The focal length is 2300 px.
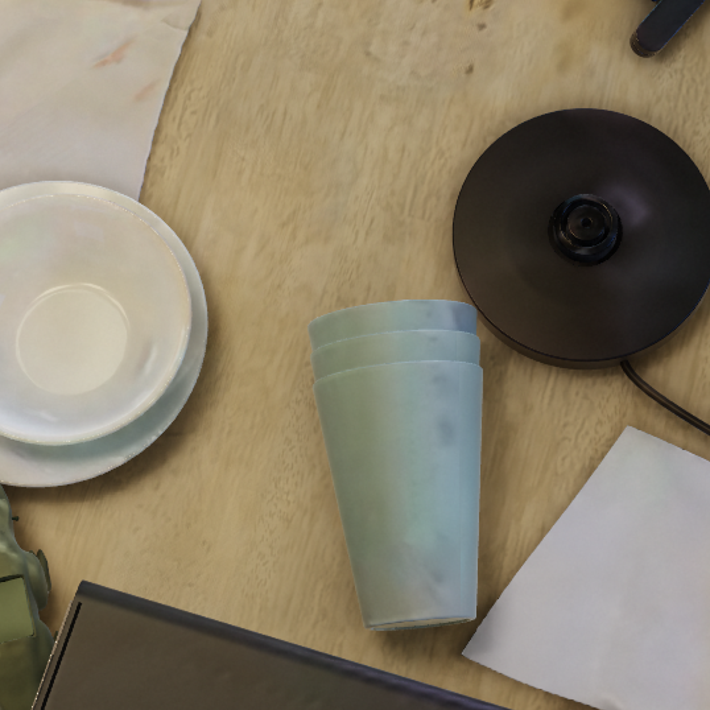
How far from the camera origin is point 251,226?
49.81 inches

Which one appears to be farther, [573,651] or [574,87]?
[574,87]

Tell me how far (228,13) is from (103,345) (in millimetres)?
210

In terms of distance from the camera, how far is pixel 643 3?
1296 millimetres

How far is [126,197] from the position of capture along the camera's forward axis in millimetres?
1249

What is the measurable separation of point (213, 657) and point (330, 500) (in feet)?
0.792

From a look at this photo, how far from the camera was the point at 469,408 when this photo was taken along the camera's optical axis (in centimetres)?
116.0

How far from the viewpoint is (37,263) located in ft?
4.090

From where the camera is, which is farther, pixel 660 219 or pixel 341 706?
pixel 660 219

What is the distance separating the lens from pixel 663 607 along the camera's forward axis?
3.876 feet

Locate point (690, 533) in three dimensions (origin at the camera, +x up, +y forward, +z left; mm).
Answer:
(-93, 1192, -174)

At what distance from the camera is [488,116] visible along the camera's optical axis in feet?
4.196

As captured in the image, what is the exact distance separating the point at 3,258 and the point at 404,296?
21.7cm

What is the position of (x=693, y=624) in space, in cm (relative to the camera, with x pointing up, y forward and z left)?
(-13.8, 117.7, -17.3)

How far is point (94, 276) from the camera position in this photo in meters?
1.249

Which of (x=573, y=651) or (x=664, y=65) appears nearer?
(x=573, y=651)

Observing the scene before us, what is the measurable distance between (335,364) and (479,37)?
0.241 meters

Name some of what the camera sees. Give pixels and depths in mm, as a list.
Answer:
- white bowl (5, 325): 1243 mm
- stacked cups (408, 533): 1138 mm
